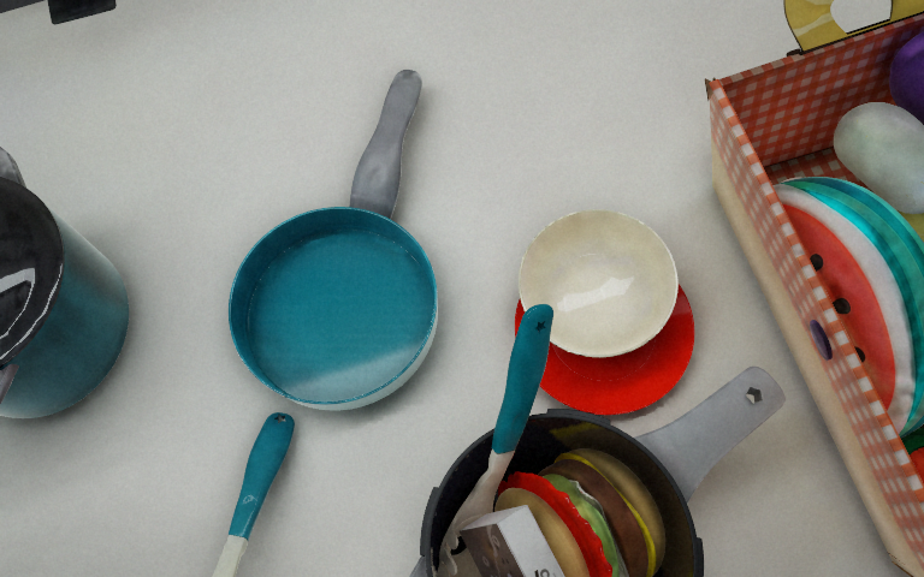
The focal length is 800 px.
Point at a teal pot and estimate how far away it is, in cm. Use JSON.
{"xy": [76, 364], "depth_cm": 42.0}
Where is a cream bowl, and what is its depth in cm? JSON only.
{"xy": [592, 291], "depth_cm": 44.7}
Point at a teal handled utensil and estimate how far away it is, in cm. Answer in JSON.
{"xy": [539, 321], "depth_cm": 32.1}
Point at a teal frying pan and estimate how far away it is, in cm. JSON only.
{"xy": [298, 310], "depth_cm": 45.7}
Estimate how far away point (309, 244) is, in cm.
47.1
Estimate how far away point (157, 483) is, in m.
0.433
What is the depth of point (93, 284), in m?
0.419
